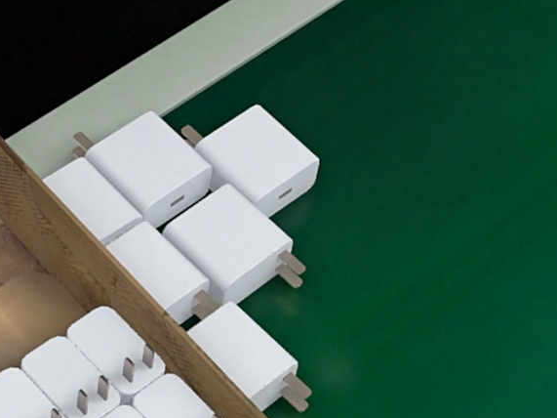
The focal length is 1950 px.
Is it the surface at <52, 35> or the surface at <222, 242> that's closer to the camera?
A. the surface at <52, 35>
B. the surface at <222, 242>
B
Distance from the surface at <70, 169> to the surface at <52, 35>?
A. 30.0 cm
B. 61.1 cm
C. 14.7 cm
B
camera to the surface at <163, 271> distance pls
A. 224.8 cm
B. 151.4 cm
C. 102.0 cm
C
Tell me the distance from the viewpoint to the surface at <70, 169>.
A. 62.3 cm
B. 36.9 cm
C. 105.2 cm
C
